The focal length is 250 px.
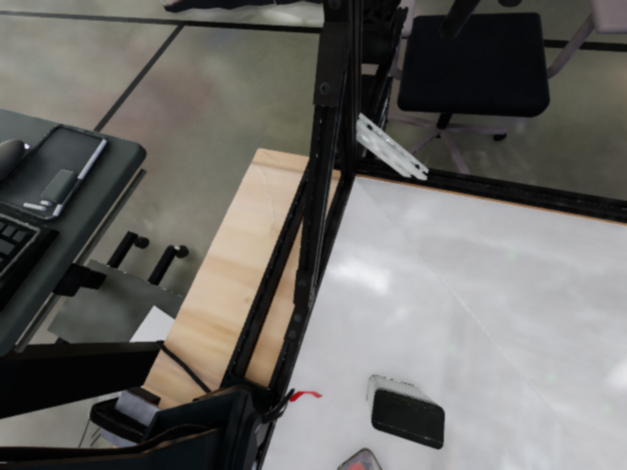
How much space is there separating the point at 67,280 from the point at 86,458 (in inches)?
13.32

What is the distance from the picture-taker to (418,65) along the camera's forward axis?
92.4cm

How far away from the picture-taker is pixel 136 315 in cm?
112.6

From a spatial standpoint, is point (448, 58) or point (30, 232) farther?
point (448, 58)

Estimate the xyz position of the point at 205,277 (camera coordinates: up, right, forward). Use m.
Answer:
(-0.065, -0.165, 0.378)

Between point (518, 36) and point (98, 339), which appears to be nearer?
point (518, 36)

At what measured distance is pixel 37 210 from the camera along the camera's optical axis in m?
0.371

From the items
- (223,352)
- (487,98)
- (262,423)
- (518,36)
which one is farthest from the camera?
(518,36)

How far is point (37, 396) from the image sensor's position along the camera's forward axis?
37.0 cm

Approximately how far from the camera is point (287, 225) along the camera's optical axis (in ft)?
1.206

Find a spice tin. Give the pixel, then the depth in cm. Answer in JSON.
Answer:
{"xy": [400, 400], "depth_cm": 21.4}

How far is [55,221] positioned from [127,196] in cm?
9.6

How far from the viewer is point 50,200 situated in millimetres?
367

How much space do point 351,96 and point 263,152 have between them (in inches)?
9.48

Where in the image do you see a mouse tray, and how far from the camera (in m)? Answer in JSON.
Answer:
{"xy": [72, 153], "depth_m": 0.407}

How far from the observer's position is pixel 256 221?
401 mm

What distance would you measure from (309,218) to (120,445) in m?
0.343

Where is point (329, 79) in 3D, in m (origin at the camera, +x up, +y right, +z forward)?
(0.124, 0.013, 0.198)

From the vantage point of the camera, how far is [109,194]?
37.1cm
